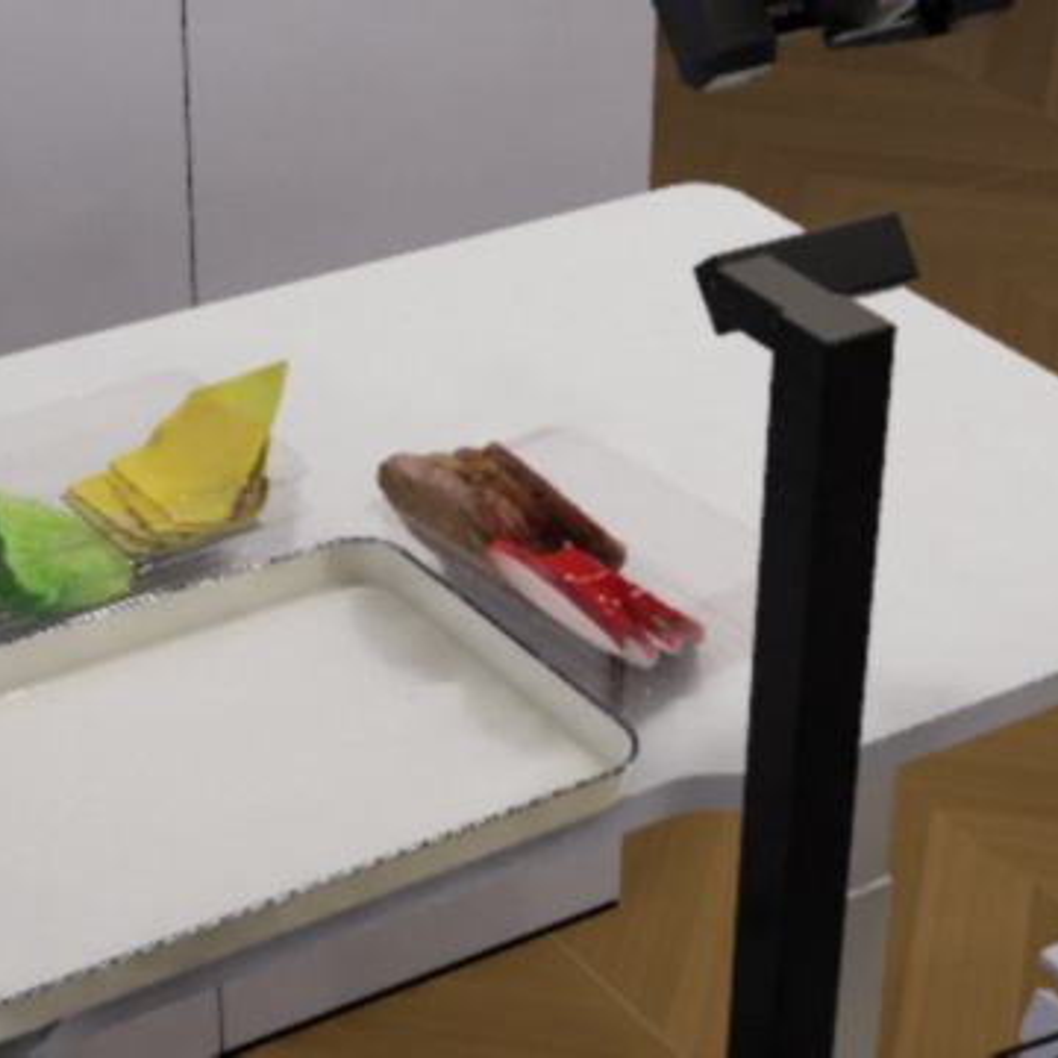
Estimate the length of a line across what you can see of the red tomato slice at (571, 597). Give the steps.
True size ≈ 7.7 cm
Endpoints: (490, 546), (622, 629)
Size in the image = √((622 − 490)² + (629 − 546)²) = 156 px
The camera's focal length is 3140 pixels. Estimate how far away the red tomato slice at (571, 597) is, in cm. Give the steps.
Depth = focal length × true size / size in the image = 3140 × 7.7 / 156 = 155.0 cm
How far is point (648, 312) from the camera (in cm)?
195.2
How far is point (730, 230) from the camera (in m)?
2.062
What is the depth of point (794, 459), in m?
1.052
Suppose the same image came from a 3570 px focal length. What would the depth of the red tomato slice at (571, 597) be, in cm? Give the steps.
Depth = focal length × true size / size in the image = 3570 × 7.7 / 156 = 176.2 cm
